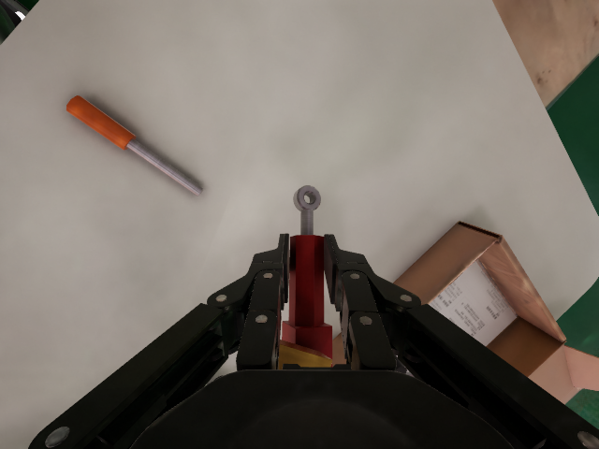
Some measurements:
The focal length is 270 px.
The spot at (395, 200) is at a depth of 0.27 metres.
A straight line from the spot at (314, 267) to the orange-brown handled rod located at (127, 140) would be 0.16 metres long.
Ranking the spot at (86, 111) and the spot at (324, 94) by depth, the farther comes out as the spot at (324, 94).
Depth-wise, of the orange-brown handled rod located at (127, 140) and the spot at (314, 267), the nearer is the spot at (314, 267).
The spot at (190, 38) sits 0.20 metres from the camera.
